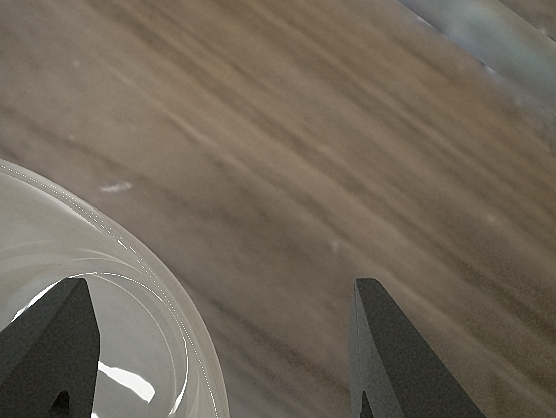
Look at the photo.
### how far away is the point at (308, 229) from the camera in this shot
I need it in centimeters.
About 19.2 centimetres

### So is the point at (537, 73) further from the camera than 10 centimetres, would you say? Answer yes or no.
Yes

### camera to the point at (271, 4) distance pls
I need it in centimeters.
About 19.7 centimetres

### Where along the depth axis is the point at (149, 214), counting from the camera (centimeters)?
About 19.3 centimetres

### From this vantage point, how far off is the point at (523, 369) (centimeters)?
About 18.9 centimetres

